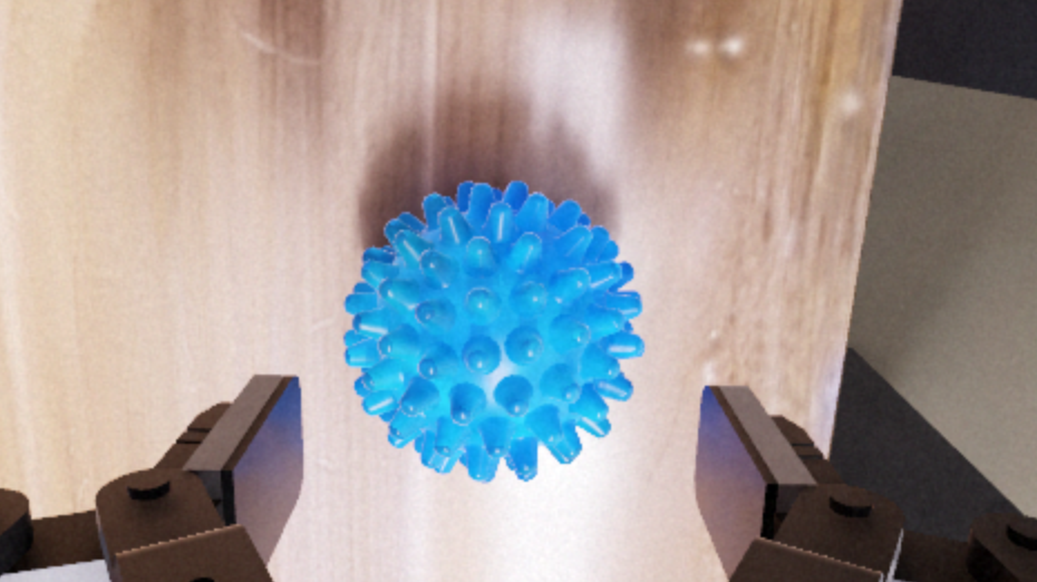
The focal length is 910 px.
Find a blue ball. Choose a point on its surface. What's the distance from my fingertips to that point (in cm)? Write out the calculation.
Where the fingertips would meet: pixel (499, 432), depth ≈ 15.4 cm
Blue ball: pixel (451, 331), depth ≈ 17.9 cm
Ahead = object depth − fingertip depth = 17.9 − 15.4 = 2.5 cm
Right of the fingertips ≈ -0.9 cm
Down from the fingertips ≈ -1.6 cm
Total distance = √(ahead² + right² + down²) = √(2.5² + (-0.9)² + (-1.6)²) = 3.1 cm
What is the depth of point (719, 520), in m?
0.138
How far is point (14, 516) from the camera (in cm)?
10.2
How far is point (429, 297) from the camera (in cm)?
18.2
